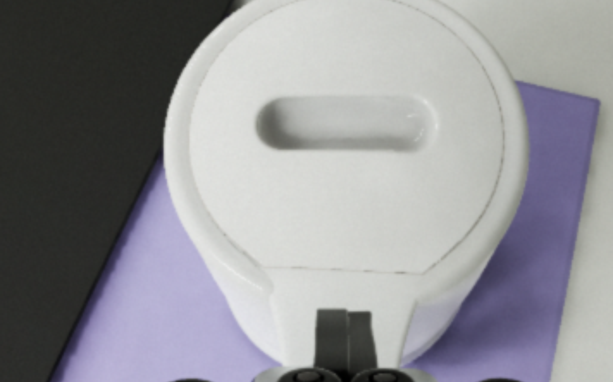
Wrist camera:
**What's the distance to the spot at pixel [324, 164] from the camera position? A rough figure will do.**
0.25m

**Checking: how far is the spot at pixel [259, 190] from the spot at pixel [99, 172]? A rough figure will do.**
0.21m

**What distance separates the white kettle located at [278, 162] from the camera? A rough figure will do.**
0.25m

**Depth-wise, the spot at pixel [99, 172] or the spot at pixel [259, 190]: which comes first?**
the spot at pixel [259, 190]

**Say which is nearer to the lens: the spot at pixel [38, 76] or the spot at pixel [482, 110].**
the spot at pixel [482, 110]

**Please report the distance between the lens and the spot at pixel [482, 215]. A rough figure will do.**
0.25m

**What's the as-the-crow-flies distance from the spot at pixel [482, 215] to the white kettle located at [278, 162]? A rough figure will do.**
0.07m

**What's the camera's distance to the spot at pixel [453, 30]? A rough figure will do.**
0.27m

